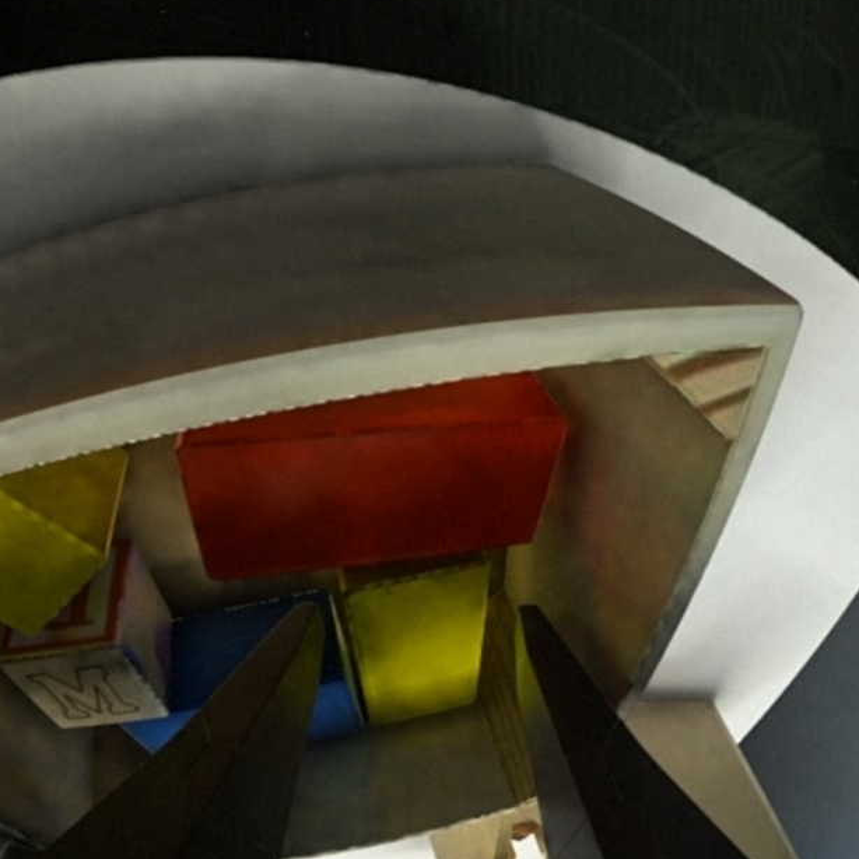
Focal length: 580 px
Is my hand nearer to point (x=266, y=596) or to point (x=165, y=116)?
point (x=266, y=596)
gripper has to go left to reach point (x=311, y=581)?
yes
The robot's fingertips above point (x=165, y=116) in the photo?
no
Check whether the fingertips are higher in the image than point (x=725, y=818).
yes
